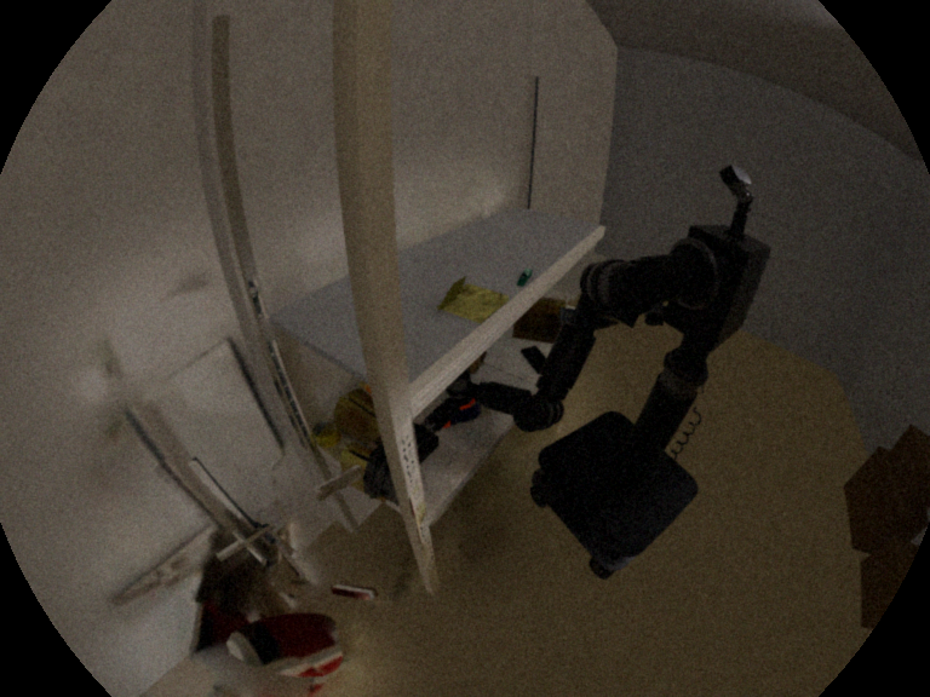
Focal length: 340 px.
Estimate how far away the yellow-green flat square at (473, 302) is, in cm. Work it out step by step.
True size ≈ 11.5 cm
Endpoints: (448, 291), (493, 312)
Size in pixels = sqrt((493 - 448)^2 + (312 - 291)^2) = 50 px
Depth = focal length * true size / size in pixels = 340 * 11.5 / 50 = 78.2 cm
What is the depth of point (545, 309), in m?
1.443
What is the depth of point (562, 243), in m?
1.223
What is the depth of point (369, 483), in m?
0.767
